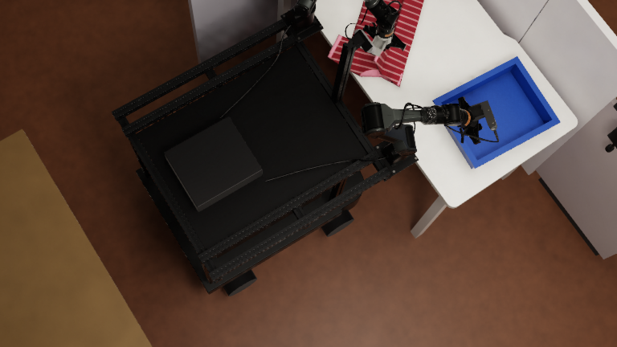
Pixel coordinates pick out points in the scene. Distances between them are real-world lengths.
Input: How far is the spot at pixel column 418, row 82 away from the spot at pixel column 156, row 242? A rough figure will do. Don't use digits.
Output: One hundred thirty-five centimetres
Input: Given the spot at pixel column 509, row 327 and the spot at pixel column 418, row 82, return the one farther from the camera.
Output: The spot at pixel column 509, row 327
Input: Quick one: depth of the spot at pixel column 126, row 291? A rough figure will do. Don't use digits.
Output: Three hundred sixty-six centimetres
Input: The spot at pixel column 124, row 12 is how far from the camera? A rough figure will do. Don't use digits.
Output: Four hundred one centimetres
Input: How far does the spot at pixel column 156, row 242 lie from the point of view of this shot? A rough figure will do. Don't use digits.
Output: Three hundred seventy-two centimetres
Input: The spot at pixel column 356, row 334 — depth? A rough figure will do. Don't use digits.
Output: Three hundred sixty-six centimetres
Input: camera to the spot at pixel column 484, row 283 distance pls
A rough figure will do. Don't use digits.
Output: Three hundred seventy-five centimetres
